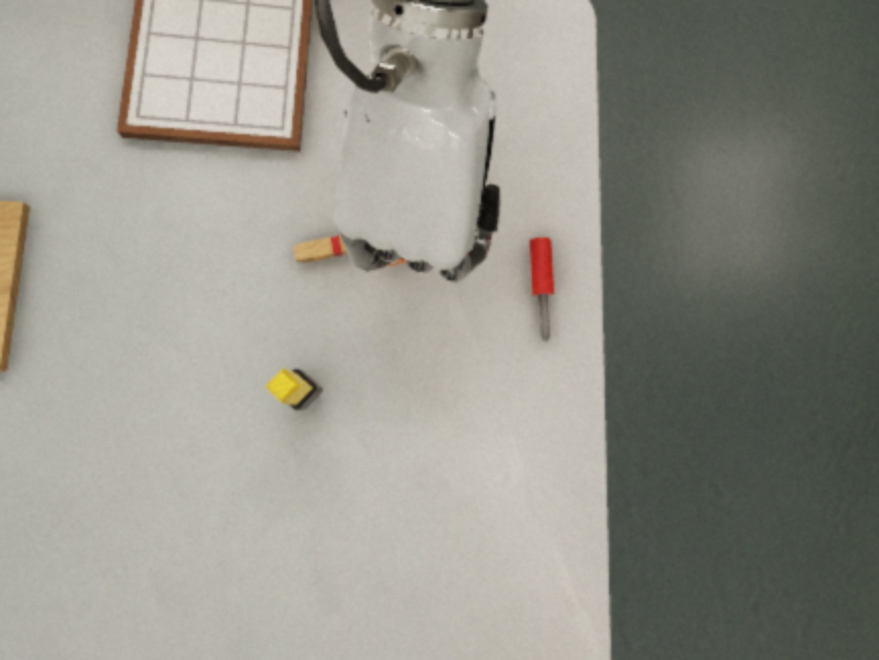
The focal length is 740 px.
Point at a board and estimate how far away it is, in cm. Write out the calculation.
Location: (195, 19)
Edge pixels: (130, 36), (308, 59)
Size in pixels = √((308 − 130)² + (59 − 36)²) = 179 px
Actual size ≈ 12.2 cm
Distance from the camera = focal length × actual size ÷ size in pixels = 740 × 12.2 ÷ 179 = 50.4 cm
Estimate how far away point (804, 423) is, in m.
1.300
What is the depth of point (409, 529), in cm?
50.0
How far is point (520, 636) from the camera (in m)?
0.499
